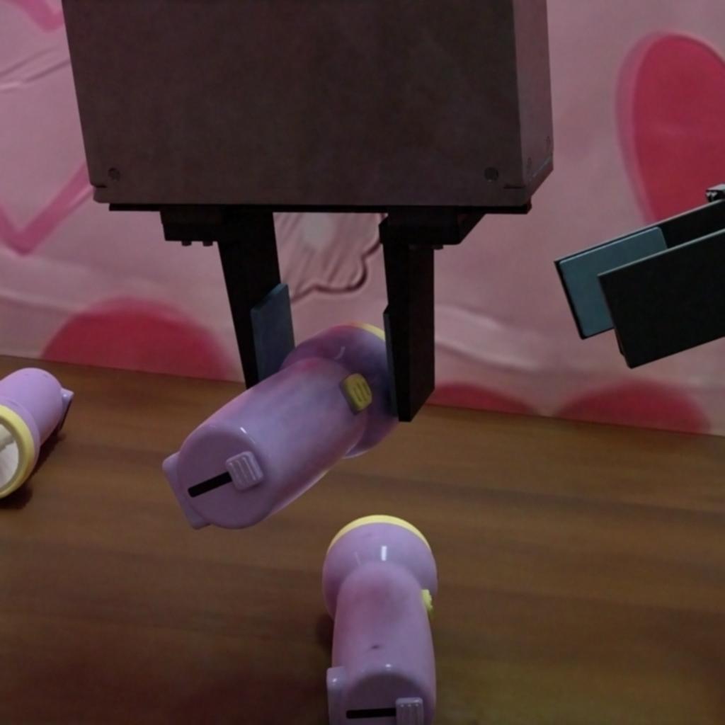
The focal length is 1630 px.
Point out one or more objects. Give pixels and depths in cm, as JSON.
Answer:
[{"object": "purple flashlight", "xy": [241, 477], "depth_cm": 48.4}]

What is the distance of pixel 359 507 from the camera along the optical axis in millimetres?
793

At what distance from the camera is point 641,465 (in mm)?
921

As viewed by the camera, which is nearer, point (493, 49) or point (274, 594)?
point (493, 49)

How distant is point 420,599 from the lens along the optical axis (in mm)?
605

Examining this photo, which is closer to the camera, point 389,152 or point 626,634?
point 389,152

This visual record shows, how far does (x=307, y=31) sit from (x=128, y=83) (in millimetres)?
67

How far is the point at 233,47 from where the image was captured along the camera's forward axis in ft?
1.71

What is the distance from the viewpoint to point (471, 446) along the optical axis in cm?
91.5

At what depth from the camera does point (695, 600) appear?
0.73m

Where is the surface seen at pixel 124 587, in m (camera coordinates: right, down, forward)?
(-0.096, 0.091, 0.663)

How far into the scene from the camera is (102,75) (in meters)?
0.54

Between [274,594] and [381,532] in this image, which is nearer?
[381,532]

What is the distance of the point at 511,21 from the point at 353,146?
66mm

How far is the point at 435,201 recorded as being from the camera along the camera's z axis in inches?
20.41

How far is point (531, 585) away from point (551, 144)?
24.9 cm

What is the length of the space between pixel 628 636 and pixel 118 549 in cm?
21.9

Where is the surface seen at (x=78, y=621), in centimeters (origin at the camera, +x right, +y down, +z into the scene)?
(-10.9, 9.9, 62.5)
